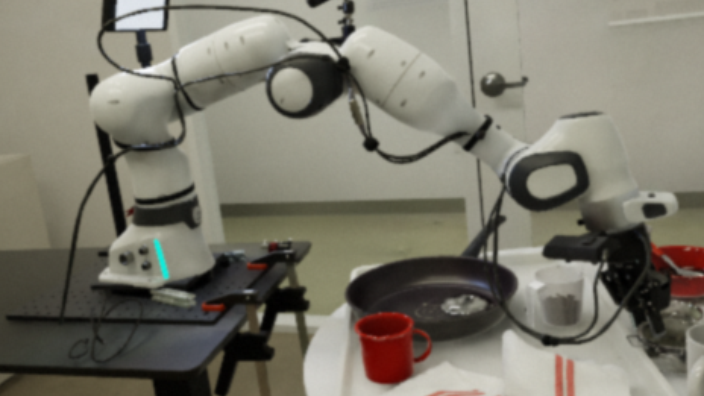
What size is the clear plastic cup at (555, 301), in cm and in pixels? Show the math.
True size ≈ 10.8 cm
Opposite edges: (555, 265), (555, 327)
Size in the image = 327 - 265 = 62 px
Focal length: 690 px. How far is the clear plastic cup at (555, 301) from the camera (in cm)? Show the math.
Depth = focal length · true size / size in the image = 690 · 10.8 / 62 = 120.2 cm
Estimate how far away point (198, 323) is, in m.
1.160
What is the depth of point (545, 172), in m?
1.018
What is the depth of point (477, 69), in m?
2.438
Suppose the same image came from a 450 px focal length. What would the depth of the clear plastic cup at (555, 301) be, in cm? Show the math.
Depth = focal length · true size / size in the image = 450 · 10.8 / 62 = 78.4 cm
